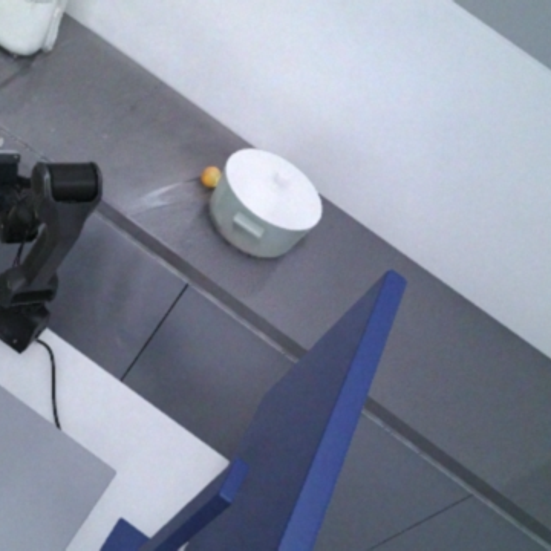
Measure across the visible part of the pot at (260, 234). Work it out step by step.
Real size ~ 22.3 cm
Edge pixels: (212, 194), (292, 244)
Size in pixels = sqrt((292 - 212)**2 + (244 - 194)**2) = 94 px
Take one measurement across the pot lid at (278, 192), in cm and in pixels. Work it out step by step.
Real size ~ 25.7 cm
Edge pixels: (229, 156), (316, 221)
Size in pixels = sqrt((316 - 229)**2 + (221 - 156)**2) = 109 px
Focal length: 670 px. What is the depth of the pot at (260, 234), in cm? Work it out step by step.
Depth = focal length * real size / size in pixels = 670 * 22.3 / 94 = 158.9 cm
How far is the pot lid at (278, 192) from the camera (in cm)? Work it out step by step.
Depth = focal length * real size / size in pixels = 670 * 25.7 / 109 = 158.0 cm
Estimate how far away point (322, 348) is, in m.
0.879
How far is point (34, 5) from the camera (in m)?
1.597
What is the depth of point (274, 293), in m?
1.578
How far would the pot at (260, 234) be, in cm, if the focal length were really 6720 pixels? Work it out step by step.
Depth = focal length * real size / size in pixels = 6720 * 22.3 / 94 = 1594.2 cm
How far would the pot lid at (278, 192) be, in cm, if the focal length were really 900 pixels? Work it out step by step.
Depth = focal length * real size / size in pixels = 900 * 25.7 / 109 = 212.2 cm
